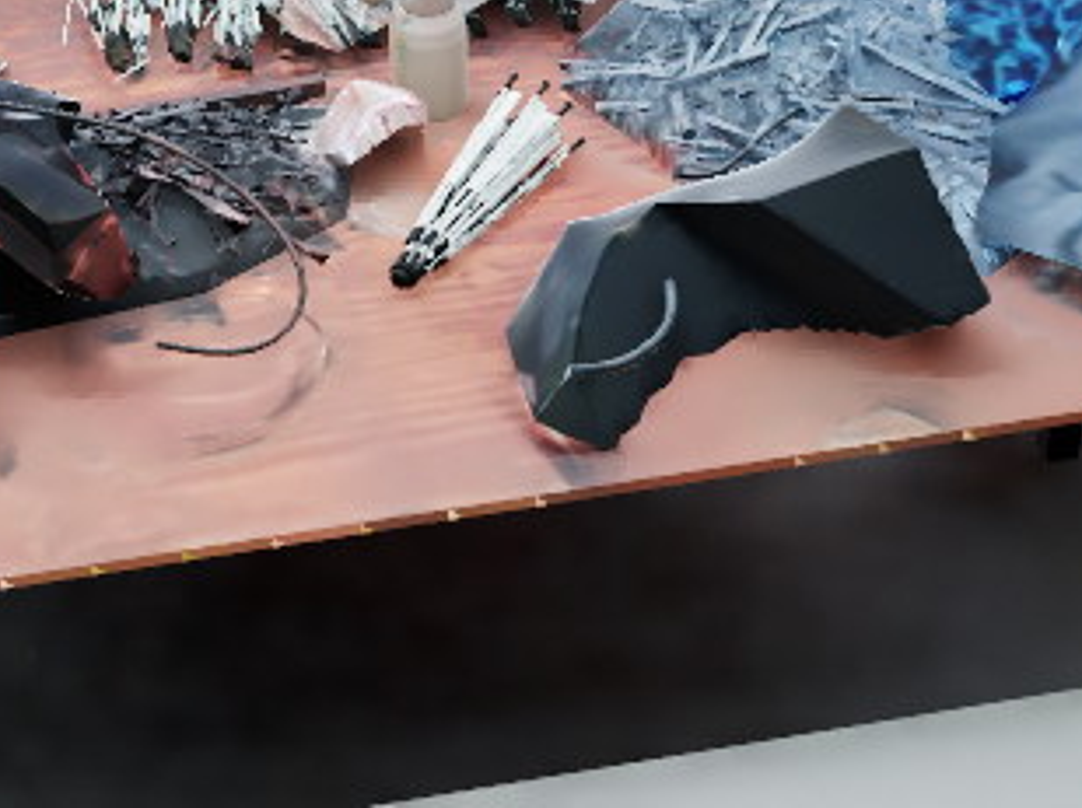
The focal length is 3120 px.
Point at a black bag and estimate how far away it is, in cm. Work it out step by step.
Pixel: (831, 257)
Edges: (512, 350), (937, 192)
Span in the image = √((937 - 512)² + (350 - 192)²) = 453 px
Actual span ≈ 37.0 cm
Depth = focal length × actual span / span in the image = 3120 × 37.0 / 453 = 254.8 cm
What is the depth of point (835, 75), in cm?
280.0
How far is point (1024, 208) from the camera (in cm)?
266.3
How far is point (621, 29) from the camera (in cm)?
293.3
